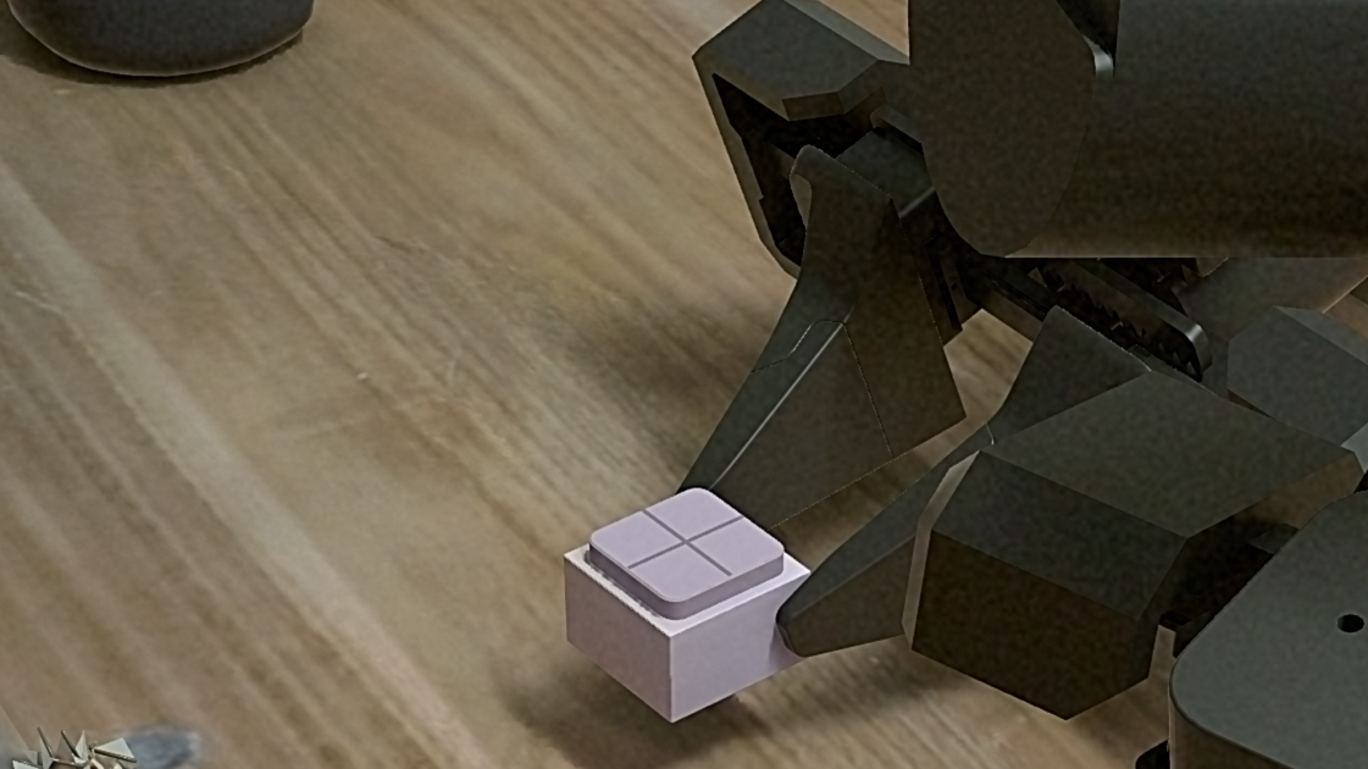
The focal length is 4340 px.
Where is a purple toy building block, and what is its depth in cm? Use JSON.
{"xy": [702, 573], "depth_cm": 76.3}
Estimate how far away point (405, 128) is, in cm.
97.1
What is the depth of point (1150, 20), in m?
0.458
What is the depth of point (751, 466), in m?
0.796
